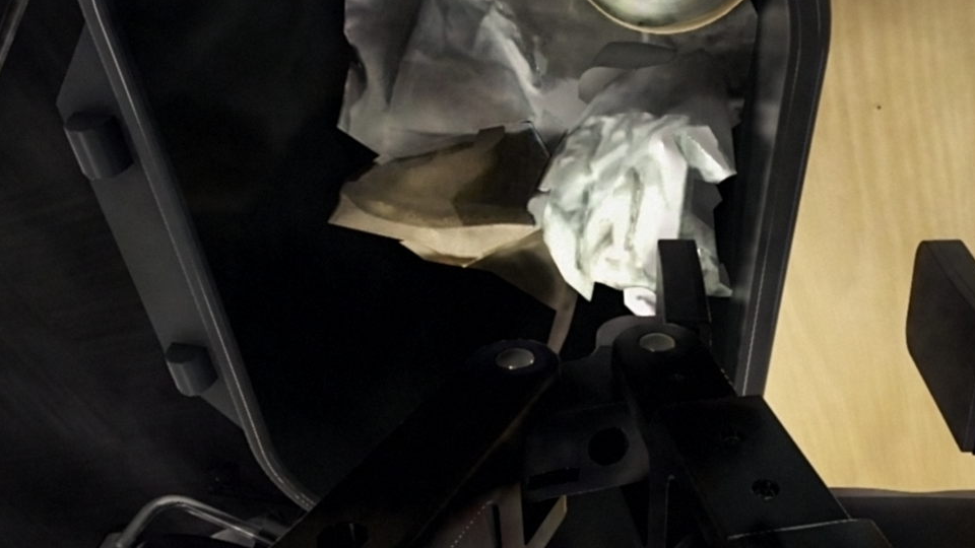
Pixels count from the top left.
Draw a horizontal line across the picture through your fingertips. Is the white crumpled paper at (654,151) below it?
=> No.
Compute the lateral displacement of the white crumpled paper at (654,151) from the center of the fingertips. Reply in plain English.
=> Roughly 25 millimetres left.
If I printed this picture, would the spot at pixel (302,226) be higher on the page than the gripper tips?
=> Yes.
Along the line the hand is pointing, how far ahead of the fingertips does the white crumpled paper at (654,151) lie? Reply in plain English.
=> 42 millimetres along the approach axis.
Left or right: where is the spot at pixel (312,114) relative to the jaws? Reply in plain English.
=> From what I can see, left.
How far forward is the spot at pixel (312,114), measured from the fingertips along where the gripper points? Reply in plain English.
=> Still 78 millimetres.
